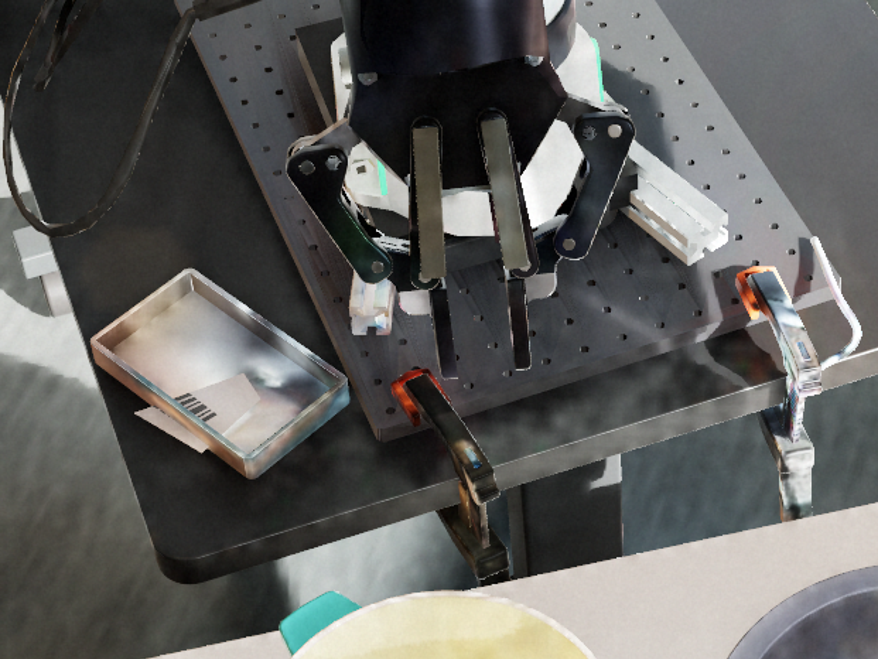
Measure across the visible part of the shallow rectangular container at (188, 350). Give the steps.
Physical size ≈ 9.6 cm
Opposite edges: (174, 436), (259, 315)
Size in pixels = √((259 − 174)² + (436 − 315)²) = 148 px
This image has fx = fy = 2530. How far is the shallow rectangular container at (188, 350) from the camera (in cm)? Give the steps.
Depth = focal length × physical size ÷ size in pixels = 2530 × 9.6 ÷ 148 = 164.1 cm
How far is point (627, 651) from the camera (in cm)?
96.8
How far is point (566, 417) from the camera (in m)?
1.54
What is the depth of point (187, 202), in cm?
168.1
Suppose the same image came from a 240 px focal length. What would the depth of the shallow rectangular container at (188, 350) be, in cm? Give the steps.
Depth = focal length × physical size ÷ size in pixels = 240 × 9.6 ÷ 148 = 15.6 cm
